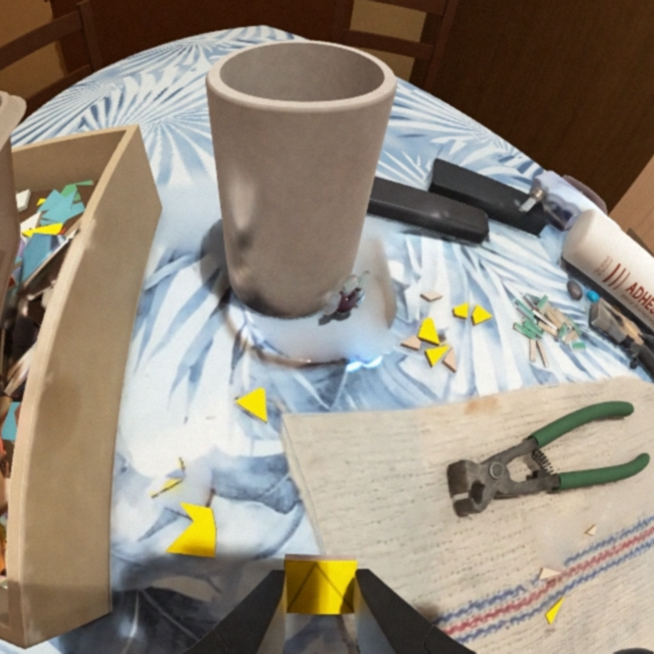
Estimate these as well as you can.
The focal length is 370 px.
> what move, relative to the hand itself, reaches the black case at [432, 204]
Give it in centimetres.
Right: 10.3 centimetres, up: 18.0 centimetres, forward: 20.1 centimetres
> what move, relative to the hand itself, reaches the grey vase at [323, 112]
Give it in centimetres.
Right: 0.4 centimetres, up: 15.2 centimetres, forward: 3.0 centimetres
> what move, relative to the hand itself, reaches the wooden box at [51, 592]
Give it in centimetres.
Left: 10.9 centimetres, down: 3.7 centimetres, forward: 1.0 centimetres
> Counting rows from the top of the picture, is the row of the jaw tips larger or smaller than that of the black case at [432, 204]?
Larger
